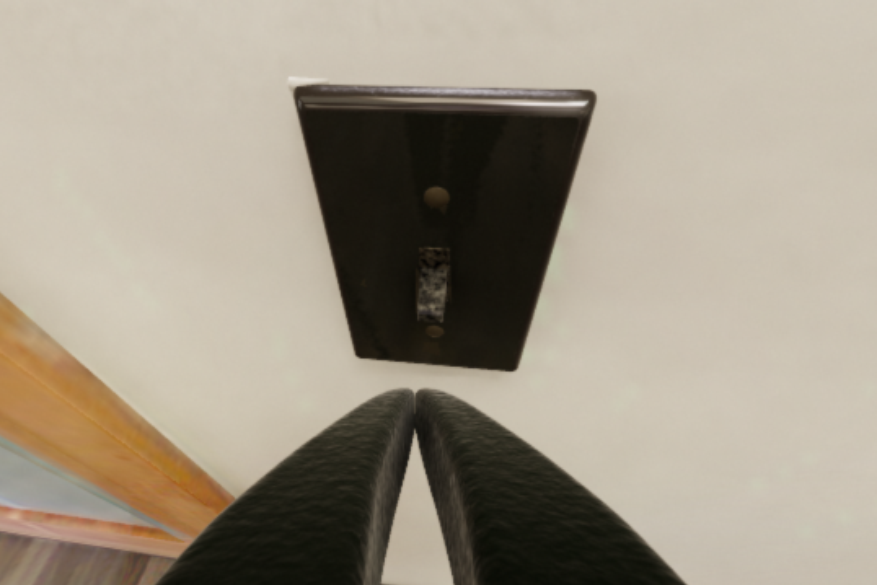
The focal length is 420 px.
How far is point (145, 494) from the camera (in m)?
0.346
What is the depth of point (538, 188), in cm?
10.4
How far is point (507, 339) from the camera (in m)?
0.152
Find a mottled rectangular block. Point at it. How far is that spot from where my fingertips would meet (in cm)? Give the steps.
Where the fingertips would meet: at (417, 419), depth: about 11.1 cm
Mottled rectangular block: at (426, 305), depth: about 12.1 cm
Forward = object depth - fingertip depth = 12.1 - 11.1 = 1.0 cm
Right of the fingertips: about 0.3 cm
Down from the fingertips: about -2.9 cm
Total distance = sqrt(forward^2 + right^2 + down^2) = sqrt(1.0^2 + 0.3^2 + (-2.9)^2) = 3.1 cm
